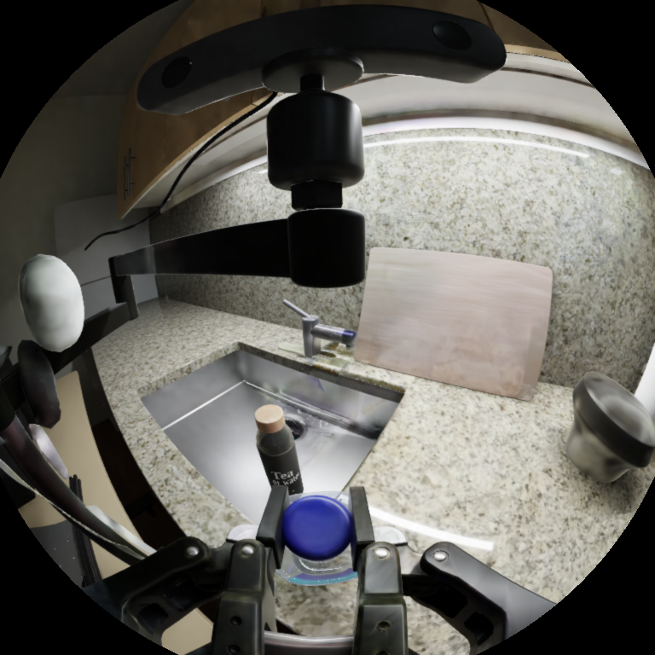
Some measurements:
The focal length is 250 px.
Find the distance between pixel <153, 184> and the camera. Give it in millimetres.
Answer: Approx. 656 mm
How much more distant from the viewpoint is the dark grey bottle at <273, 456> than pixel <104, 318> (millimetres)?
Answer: Approx. 160 mm
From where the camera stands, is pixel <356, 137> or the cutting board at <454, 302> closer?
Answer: Pixel <356, 137>
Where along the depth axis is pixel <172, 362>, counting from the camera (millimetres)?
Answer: Approx. 649 mm
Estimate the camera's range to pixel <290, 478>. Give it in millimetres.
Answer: Approx. 392 mm
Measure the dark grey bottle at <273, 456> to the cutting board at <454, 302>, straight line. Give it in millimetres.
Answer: Approx. 479 mm
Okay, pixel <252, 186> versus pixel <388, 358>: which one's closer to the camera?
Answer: Pixel <388, 358>
